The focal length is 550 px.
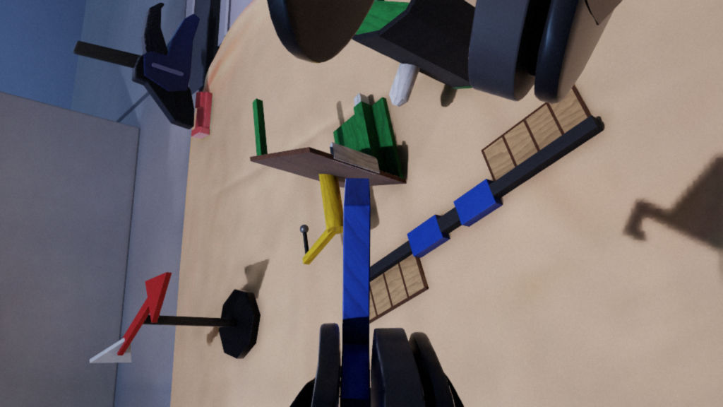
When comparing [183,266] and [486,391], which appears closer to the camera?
[486,391]

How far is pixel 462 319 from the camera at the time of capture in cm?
34.9

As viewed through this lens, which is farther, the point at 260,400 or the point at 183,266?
the point at 183,266

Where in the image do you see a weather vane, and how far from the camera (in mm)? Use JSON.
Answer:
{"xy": [240, 326], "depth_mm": 537}

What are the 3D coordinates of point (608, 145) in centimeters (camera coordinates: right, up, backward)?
(13.3, 3.1, -29.7)

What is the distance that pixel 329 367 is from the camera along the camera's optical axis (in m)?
0.098

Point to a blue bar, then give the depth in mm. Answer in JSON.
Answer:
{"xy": [355, 270], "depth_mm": 122}

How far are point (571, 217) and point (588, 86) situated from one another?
0.076 metres

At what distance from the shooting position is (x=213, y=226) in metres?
0.636

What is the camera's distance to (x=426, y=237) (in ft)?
1.227

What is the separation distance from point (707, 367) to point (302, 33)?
9.83 inches

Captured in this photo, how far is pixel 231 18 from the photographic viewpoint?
702 millimetres

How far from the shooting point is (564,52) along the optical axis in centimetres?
6.1

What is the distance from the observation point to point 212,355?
1.918ft

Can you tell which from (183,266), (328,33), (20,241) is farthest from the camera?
(20,241)

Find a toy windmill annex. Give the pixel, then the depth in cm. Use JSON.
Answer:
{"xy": [347, 157], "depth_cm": 37.3}

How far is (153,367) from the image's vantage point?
696 millimetres

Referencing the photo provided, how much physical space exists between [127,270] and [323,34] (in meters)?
0.829

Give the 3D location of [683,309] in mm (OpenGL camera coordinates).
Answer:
(150, -49, -255)

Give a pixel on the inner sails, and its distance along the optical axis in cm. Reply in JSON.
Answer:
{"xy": [559, 129], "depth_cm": 31.8}

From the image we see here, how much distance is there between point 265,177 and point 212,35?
28.0 centimetres
